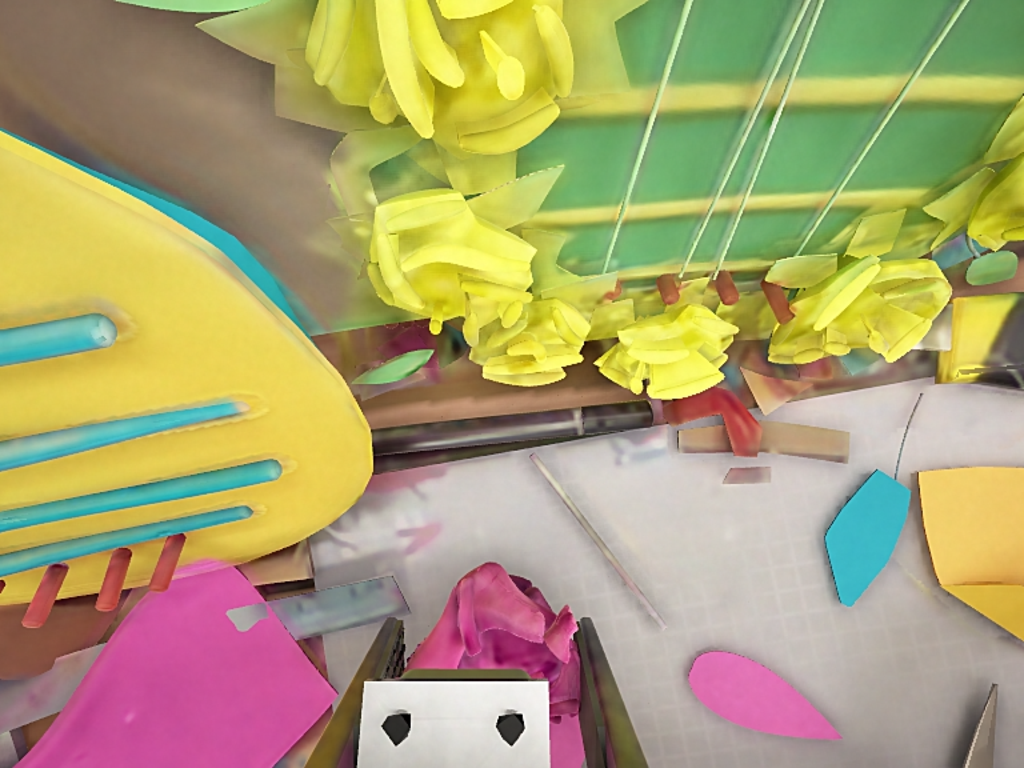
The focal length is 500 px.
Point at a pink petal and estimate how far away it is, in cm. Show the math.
Position in the image: (751, 688)
Opposite edges: (692, 666), (837, 738)
Size in the image = √((837 - 692)² + (738 - 666)²) = 162 px
Physical size ≈ 6.3 cm
Depth = focal length · physical size / size in the image = 500 · 6.3 / 162 = 19.4 cm
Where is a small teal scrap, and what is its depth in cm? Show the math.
Position in the image: (878, 522)
Opposite edges: (834, 579), (899, 482)
Size in the image = √((899 - 834)² + (579 - 482)²) = 117 px
Physical size ≈ 4.8 cm
Depth = focal length · physical size / size in the image = 500 · 4.8 / 117 = 20.5 cm
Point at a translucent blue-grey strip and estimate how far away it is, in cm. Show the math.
Position in the image: (350, 606)
Opposite edges: (314, 592), (323, 634)
Size in the image = √((323 - 314)² + (634 - 592)²) = 43 px
Physical size ≈ 1.9 cm
Depth = focal length · physical size / size in the image = 500 · 1.9 / 43 = 22.1 cm
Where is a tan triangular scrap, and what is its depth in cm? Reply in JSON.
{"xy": [771, 400], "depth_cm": 21.4}
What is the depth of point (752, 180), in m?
0.145
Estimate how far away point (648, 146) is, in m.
0.132
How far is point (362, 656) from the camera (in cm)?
22.3
